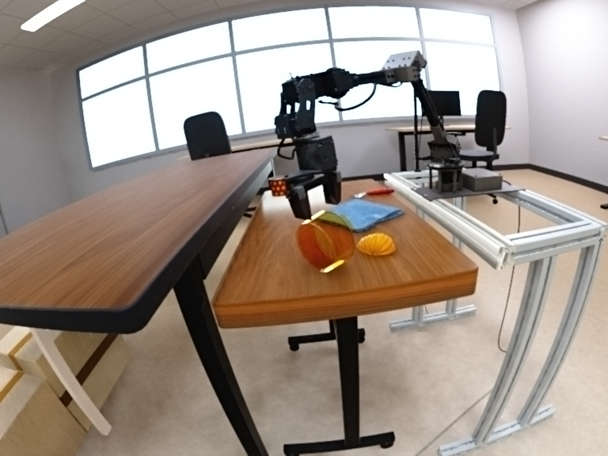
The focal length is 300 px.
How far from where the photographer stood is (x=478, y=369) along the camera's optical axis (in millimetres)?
887

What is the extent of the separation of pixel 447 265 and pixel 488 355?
84.5cm

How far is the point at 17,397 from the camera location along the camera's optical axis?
0.528 metres

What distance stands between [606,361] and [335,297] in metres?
1.251

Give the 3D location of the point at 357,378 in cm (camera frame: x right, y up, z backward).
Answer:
(11.1, -31.3, -56.7)

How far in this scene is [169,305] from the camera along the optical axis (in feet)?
5.255

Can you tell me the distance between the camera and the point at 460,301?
129.9 centimetres

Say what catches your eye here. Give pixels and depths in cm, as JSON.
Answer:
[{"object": "transparent cup", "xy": [322, 243], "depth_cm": 41.4}]

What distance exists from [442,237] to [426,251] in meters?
0.065

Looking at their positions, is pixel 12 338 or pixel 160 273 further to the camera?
pixel 12 338

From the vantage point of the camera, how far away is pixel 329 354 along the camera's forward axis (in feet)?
3.688

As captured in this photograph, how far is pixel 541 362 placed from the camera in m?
0.810

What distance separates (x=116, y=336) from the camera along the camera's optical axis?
3.581 feet

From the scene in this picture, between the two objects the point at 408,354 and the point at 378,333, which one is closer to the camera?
the point at 408,354

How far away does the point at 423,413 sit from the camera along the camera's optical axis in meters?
0.776

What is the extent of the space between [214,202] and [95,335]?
951mm

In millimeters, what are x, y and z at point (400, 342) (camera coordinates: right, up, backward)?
(390, -464, -1122)

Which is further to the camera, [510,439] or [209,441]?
[209,441]
